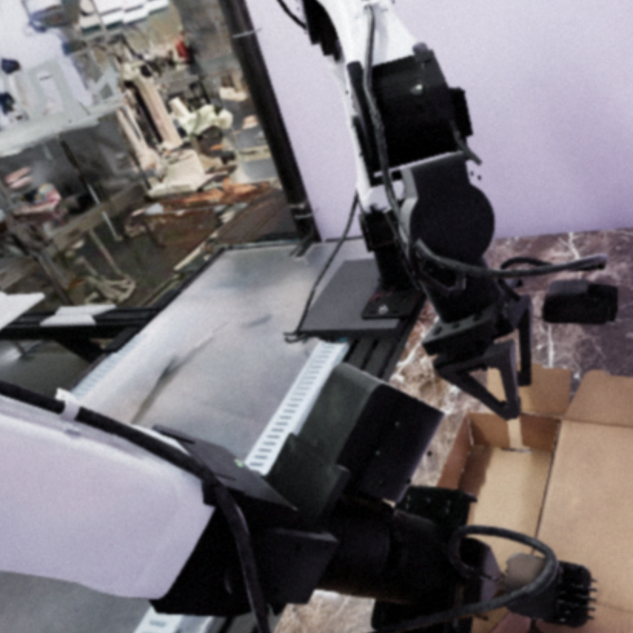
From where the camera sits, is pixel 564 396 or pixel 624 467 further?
pixel 564 396

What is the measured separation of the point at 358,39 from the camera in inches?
18.18

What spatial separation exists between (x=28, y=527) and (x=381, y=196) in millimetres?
610

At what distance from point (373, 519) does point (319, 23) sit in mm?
502

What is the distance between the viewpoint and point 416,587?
0.327 meters

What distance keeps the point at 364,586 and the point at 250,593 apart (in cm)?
10.4

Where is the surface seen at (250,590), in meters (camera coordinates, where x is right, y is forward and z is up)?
(-0.028, 0.229, -0.115)

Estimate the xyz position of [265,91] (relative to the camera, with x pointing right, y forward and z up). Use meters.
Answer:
(-0.079, 0.992, 0.366)

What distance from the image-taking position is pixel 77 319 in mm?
1082

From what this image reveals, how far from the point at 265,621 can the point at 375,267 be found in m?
0.736

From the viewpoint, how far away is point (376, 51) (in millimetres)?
449

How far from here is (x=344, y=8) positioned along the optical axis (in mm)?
482

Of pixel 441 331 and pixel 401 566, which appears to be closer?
pixel 401 566

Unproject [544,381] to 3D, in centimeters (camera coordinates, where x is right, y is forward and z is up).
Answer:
(23.5, 55.2, -6.6)

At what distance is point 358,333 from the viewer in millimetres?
785

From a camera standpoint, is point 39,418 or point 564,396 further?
point 564,396

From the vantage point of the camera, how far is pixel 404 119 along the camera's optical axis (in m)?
0.420

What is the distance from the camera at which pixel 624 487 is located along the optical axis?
0.397m

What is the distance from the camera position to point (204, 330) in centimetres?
94.3

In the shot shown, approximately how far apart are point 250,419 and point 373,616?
358mm

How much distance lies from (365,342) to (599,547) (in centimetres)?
45.0

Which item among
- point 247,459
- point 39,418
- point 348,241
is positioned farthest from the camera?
point 348,241

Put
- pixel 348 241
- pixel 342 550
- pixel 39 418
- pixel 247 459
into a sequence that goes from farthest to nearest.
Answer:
pixel 348 241
pixel 247 459
pixel 342 550
pixel 39 418
